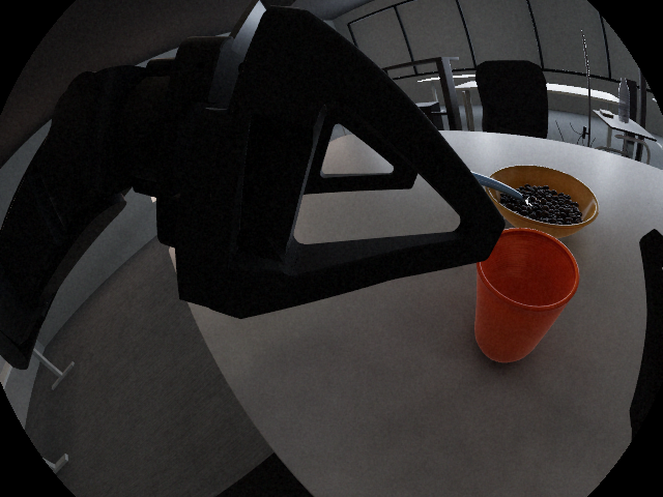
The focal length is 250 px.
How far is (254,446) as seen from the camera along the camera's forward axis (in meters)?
0.726

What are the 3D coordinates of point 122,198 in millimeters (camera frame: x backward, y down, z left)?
(-121, -34, 140)

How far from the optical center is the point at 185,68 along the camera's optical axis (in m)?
0.042

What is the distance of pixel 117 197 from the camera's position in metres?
0.114

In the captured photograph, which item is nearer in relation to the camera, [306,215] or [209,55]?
[209,55]

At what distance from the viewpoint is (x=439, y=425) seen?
5.12 inches

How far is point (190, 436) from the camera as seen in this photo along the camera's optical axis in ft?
2.595

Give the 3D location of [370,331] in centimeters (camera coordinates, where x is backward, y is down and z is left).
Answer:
(-21.6, 7.7, -3.6)

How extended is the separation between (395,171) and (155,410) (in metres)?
1.630

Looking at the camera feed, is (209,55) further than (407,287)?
No

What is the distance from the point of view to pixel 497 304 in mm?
110

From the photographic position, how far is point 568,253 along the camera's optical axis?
10.2cm

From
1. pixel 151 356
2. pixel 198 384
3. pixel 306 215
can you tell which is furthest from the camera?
pixel 151 356

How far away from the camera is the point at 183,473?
0.625 meters

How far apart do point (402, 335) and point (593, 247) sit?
0.258 m

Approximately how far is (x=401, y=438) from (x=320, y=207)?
0.390 meters

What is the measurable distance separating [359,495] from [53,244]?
262 mm
